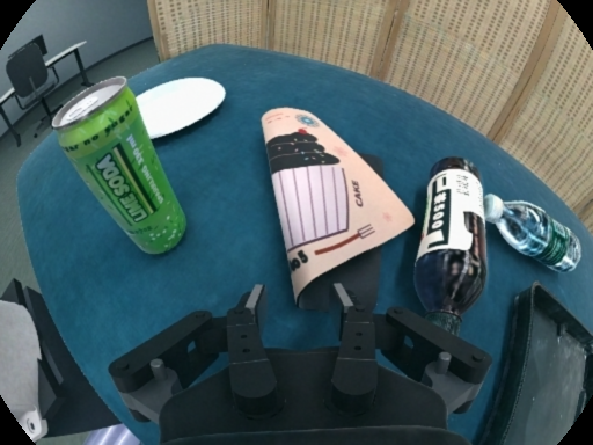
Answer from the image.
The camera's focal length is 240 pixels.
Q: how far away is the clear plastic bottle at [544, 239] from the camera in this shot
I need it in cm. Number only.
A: 17.7
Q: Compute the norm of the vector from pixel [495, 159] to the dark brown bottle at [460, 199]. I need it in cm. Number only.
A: 32.3
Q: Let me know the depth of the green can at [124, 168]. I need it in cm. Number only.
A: 11.2
